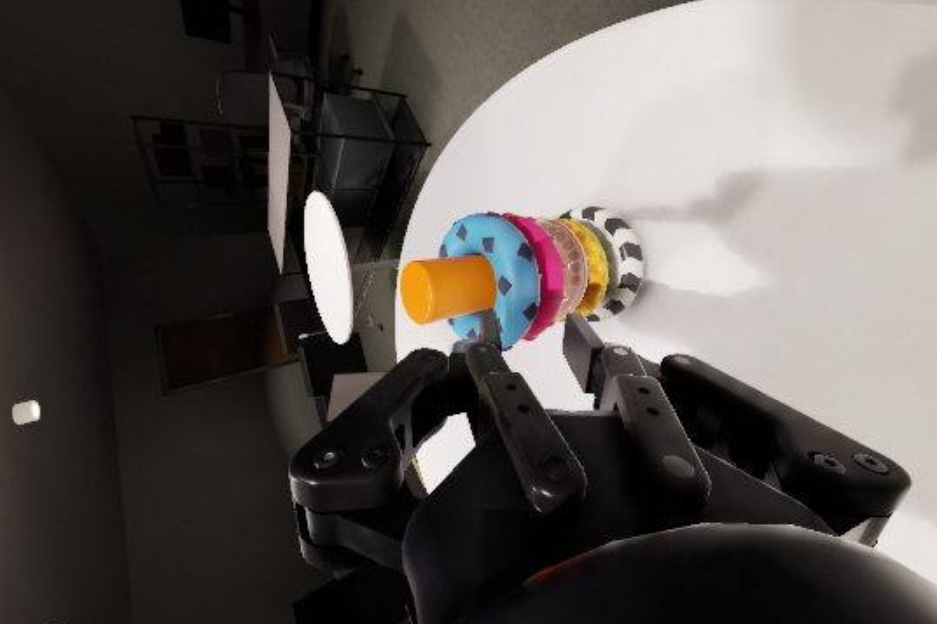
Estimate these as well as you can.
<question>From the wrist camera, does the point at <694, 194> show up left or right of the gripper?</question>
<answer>right</answer>
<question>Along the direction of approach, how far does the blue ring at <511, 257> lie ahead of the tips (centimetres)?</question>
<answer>4.8</answer>
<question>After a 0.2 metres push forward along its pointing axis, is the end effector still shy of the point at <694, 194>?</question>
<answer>No.</answer>
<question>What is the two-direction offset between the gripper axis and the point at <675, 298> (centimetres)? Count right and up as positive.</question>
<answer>(+13.6, -2.4)</answer>
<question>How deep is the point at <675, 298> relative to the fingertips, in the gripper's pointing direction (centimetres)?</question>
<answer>10.3</answer>
